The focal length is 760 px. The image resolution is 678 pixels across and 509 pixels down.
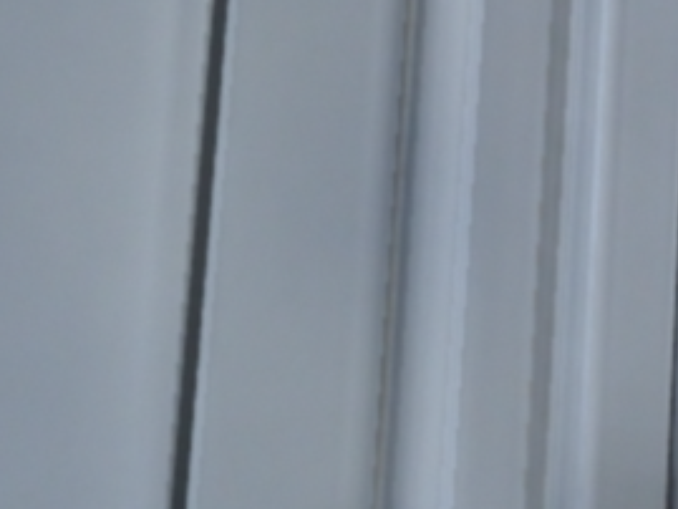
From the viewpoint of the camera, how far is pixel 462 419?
0.677 feet

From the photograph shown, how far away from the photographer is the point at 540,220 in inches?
8.82

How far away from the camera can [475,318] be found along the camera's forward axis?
0.207 meters

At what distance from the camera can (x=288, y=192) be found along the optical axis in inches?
6.80

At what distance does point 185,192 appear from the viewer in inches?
6.26

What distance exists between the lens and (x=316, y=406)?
7.07 inches

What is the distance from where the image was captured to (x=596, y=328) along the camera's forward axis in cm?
23.8

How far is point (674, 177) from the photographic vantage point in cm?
26.0
